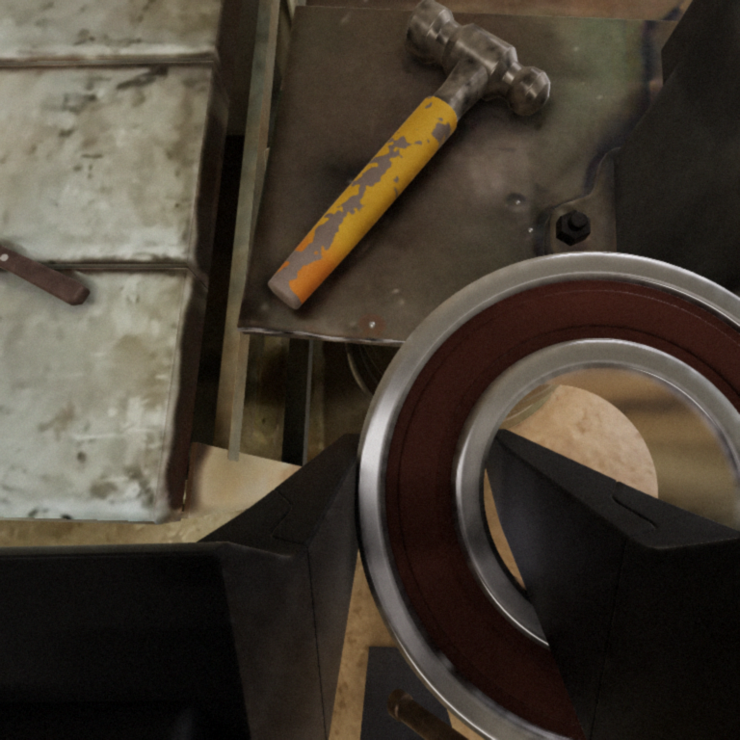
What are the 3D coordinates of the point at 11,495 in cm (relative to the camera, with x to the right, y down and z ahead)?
(-24.6, 8.6, 31.1)

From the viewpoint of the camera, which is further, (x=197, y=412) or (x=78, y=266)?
(x=197, y=412)

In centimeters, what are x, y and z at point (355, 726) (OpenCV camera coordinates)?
(-3.3, 79.1, 100.6)

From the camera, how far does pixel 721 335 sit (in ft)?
0.308

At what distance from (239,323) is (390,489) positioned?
206 millimetres

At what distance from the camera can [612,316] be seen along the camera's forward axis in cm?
9.4

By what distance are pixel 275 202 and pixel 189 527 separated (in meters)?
1.046

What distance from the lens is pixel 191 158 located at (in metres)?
0.374

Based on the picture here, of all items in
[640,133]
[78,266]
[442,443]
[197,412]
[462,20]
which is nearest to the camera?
[442,443]

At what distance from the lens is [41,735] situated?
0.036 m

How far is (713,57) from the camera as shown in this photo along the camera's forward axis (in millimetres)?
186

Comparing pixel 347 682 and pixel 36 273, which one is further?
pixel 347 682

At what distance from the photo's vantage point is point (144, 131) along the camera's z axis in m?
0.382

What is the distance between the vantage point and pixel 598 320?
9.4 centimetres

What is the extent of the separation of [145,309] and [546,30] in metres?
0.352

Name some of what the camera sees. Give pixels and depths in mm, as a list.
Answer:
- yellow handled hammer (416,143): 268 mm
- small knife (53,287): 336 mm

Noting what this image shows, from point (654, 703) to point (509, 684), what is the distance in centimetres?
3.7

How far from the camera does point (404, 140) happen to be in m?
0.268
